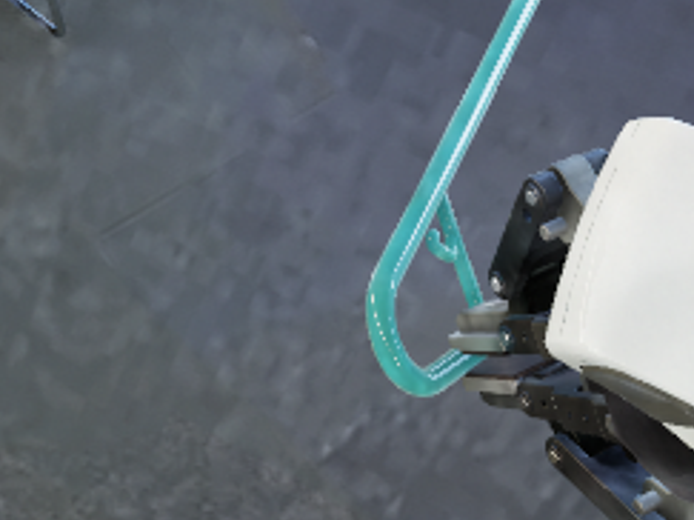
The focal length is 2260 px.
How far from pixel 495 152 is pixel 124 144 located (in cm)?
41.5

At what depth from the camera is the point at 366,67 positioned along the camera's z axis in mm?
2567

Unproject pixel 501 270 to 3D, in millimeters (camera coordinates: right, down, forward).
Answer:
(47, 3, 698)

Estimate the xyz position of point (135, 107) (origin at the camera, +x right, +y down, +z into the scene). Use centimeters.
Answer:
(-24.0, -17.4, 255.9)

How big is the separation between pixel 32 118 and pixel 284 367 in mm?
489

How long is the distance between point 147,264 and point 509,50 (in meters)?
1.61

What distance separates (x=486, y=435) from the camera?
2.20 m

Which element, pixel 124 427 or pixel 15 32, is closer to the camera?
pixel 124 427

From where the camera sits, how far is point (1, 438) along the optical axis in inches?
88.66

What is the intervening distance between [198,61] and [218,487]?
0.61 m

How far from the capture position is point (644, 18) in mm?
2577

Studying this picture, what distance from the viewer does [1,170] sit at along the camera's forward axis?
2511 millimetres

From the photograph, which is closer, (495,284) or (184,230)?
(495,284)

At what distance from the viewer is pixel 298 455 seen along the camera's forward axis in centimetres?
220.3

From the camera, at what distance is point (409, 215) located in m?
0.74

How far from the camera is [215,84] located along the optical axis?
2.57 m

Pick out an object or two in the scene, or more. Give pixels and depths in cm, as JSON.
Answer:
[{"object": "green coat hanger", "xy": [481, 87], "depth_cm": 78.9}]

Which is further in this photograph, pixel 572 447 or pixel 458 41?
pixel 458 41
